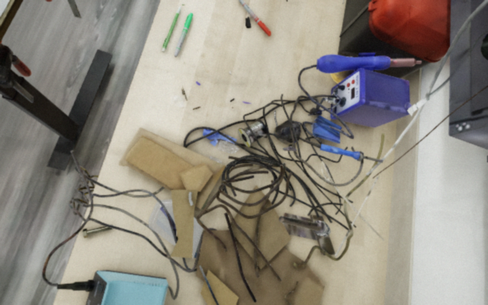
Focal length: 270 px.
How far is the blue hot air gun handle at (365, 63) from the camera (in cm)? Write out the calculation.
True span ≈ 25.6 cm
Edges: (316, 63), (420, 63)
Span in pixels = 420 - 316 = 104 px
Distance from the camera = focal length · true span / span in pixels = 270 · 25.6 / 104 = 66.5 cm
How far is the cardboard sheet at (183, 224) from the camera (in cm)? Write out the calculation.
True span ≈ 14.1 cm
Edges: (183, 257), (184, 189)
Span in pixels = √((184 - 183)² + (257 - 189)²) = 68 px
Distance from the camera = focal length · true span / span in pixels = 270 · 14.1 / 68 = 56.0 cm
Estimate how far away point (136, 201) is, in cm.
60.9
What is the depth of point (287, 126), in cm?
72.8
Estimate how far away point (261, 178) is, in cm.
69.8
